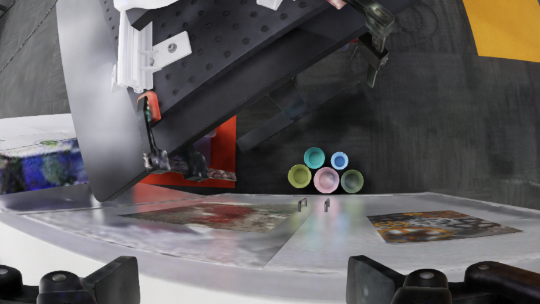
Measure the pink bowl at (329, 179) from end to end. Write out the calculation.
Real size ≈ 10.9 cm
Edges: (326, 167), (326, 193)
Apparent size = 193 − 167 = 26 px
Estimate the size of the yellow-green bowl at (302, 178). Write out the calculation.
Real size ≈ 9.9 cm
Edges: (299, 164), (299, 188)
Apparent size = 188 − 164 = 24 px
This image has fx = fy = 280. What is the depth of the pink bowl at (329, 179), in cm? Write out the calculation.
Distance from the camera = focal length × real size / apparent size = 280 × 10.9 / 26 = 117.4 cm
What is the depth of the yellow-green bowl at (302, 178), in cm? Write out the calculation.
Distance from the camera = focal length × real size / apparent size = 280 × 9.9 / 24 = 115.5 cm
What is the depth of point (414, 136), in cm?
101.2
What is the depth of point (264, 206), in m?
0.712
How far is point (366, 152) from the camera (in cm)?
108.6
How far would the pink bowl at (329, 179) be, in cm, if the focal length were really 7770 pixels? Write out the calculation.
Distance from the camera = focal length × real size / apparent size = 7770 × 10.9 / 26 = 3257.4 cm
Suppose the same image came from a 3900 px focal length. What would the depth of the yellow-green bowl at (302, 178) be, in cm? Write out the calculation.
Distance from the camera = focal length × real size / apparent size = 3900 × 9.9 / 24 = 1608.8 cm
